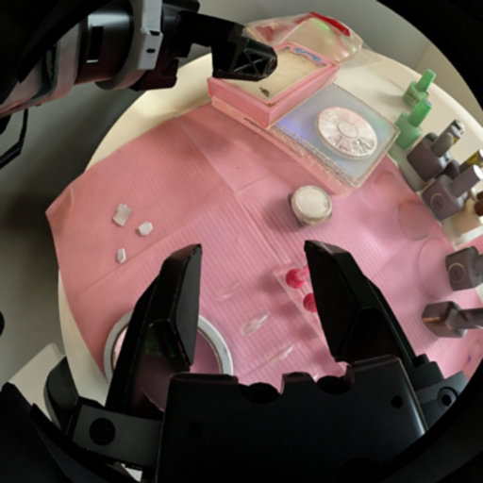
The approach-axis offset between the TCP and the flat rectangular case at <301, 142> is 10.8 centimeters.
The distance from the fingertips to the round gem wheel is 14.8 centimeters.
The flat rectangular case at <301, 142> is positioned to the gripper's right.
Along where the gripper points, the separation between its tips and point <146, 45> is 2.3 centimeters.
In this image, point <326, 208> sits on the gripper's right.
